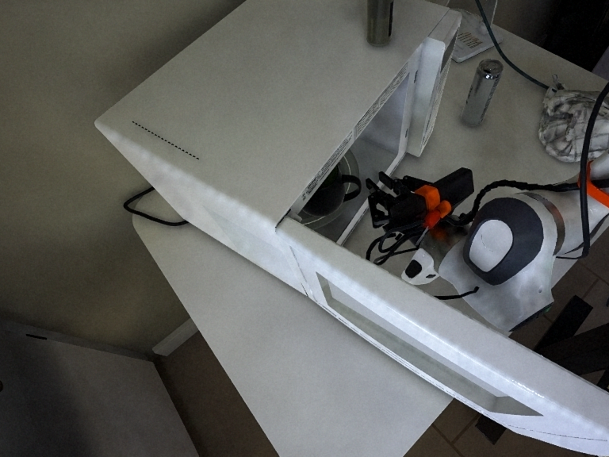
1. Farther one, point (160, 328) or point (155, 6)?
point (160, 328)
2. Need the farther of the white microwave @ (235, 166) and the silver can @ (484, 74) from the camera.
silver can
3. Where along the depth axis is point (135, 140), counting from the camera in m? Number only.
0.524
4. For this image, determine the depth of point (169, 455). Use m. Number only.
1.035
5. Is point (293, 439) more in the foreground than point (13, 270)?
yep
